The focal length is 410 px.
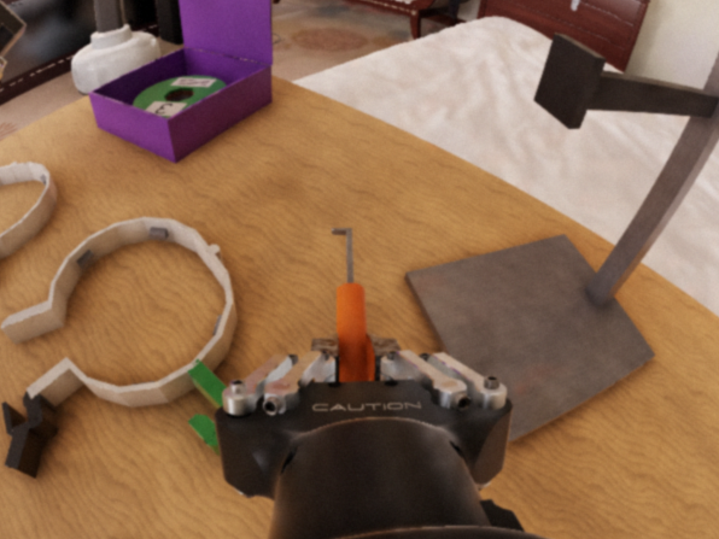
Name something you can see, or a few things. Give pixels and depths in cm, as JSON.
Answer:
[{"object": "rack", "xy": [480, 314], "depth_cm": 30.1}, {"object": "white open ring", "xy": [19, 450], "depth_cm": 17.5}, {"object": "white collar", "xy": [36, 218], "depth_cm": 31.2}]

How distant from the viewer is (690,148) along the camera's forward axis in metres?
0.199

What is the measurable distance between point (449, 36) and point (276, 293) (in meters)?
1.052

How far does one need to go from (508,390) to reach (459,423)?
0.566 ft

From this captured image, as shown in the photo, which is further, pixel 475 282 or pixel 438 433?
pixel 475 282

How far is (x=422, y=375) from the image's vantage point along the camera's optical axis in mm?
135

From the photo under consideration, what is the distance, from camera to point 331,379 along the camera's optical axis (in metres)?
0.164

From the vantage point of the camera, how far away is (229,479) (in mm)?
112

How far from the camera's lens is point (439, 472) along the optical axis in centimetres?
7.2

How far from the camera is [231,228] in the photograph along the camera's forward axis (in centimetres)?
34.7

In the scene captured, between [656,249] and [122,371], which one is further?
[656,249]

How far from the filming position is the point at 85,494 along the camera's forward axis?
187 mm

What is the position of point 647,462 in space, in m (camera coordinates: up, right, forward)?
(-0.147, 0.217, 0.233)

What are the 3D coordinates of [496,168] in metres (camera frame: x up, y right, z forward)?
(0.149, 0.205, 0.576)

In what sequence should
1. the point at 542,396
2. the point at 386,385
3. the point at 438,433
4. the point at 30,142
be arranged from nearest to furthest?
1. the point at 438,433
2. the point at 386,385
3. the point at 542,396
4. the point at 30,142

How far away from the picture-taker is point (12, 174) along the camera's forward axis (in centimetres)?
35.3

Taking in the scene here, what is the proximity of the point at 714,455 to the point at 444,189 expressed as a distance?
0.371 metres

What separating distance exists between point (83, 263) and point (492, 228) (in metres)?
0.370
